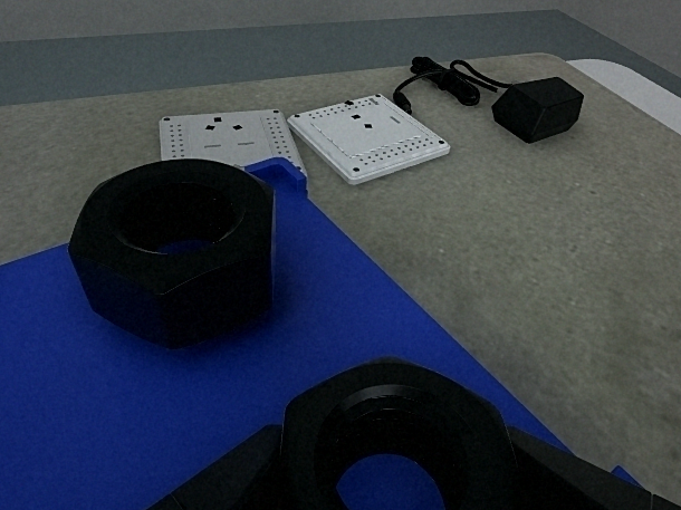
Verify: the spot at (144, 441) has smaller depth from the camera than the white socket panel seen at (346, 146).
yes
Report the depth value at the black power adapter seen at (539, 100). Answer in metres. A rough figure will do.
0.36 metres
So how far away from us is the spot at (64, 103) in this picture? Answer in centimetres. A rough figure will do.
37 centimetres
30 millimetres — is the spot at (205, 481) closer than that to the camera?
no
